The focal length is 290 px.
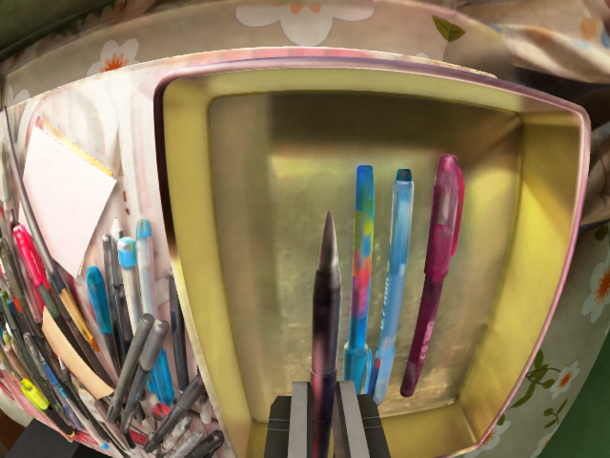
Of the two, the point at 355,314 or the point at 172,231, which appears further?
the point at 355,314

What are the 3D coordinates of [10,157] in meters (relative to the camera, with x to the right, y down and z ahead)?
(-0.196, -0.047, 0.113)

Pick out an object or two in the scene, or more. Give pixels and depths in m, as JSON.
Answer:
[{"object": "sticky note", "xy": [51, 188], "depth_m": 0.126}, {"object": "magenta pen", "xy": [436, 259], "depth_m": 0.123}, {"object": "dark grey pen", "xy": [133, 357], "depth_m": 0.142}, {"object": "dark purple pen", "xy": [329, 316], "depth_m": 0.075}, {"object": "grey capped pen", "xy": [152, 349], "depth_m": 0.137}]

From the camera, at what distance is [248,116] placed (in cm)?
11.5

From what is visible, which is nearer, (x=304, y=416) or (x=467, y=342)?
(x=304, y=416)

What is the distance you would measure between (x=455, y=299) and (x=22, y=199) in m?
0.280

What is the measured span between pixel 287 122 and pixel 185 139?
1.76 inches

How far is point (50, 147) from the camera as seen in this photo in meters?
0.119

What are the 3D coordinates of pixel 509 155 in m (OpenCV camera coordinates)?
(0.107, -0.039, 0.120)

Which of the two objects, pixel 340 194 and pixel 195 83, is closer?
pixel 195 83

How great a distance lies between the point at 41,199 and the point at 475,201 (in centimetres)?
25.8

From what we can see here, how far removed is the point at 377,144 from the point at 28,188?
218 millimetres

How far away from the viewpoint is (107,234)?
0.134 meters

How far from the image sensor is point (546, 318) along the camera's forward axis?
0.098 metres

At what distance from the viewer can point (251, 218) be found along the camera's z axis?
0.423ft

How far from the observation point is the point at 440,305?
0.146 metres

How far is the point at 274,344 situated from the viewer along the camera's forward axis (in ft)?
0.497

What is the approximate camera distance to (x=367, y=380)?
0.493 ft
